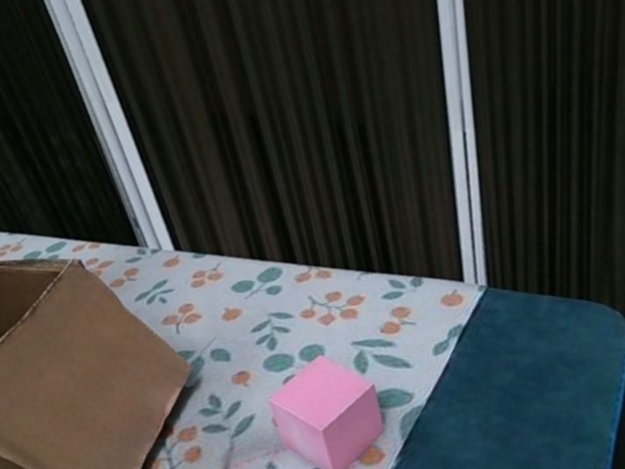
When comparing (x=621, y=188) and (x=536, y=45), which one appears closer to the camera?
(x=621, y=188)

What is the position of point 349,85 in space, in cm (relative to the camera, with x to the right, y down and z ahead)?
(7.3, -28.4, 123.1)

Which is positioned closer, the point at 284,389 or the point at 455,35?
the point at 284,389

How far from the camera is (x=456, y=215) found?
1.337 m

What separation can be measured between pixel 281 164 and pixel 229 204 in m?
0.155

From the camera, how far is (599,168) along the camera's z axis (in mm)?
868

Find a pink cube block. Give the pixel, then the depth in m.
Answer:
(333, 425), 0.521 m

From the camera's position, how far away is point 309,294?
2.627 feet

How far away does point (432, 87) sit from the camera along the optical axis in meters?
1.209

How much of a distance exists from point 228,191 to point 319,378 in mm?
867

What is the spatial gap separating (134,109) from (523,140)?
76.6cm

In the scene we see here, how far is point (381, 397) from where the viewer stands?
616 mm

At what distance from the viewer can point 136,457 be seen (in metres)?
0.584

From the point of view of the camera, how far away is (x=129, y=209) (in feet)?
6.087

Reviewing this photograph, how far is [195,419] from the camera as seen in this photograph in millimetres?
647

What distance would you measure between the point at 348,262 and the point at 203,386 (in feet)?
2.554

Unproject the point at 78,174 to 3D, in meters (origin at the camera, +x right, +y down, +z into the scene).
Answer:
(-0.627, -0.159, 1.759)

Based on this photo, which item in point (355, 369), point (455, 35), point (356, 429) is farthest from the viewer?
point (455, 35)
